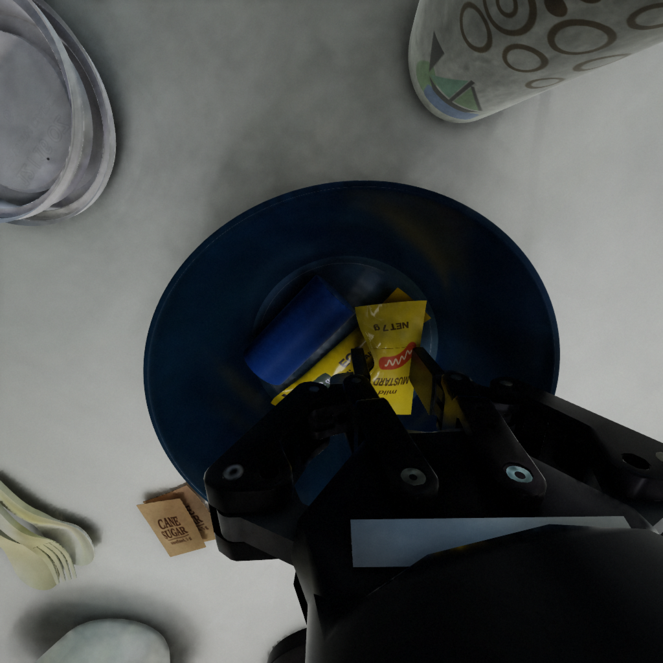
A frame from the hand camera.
| jaw alignment to the sugar packet at (x=163, y=522) | left by 16.0 centimeters, down by 13.5 centimeters |
| jaw alignment to the cream spoon at (x=78, y=539) | left by 23.6 centimeters, down by 15.9 centimeters |
| jaw alignment to the cream plastic fork at (x=42, y=546) | left by 25.7 centimeters, down by 15.8 centimeters |
| TCP approach offset of the cream spoon at (x=78, y=539) | 1.3 centimeters |
| estimated depth of the sugar packet at (x=163, y=522) | 22.0 centimeters |
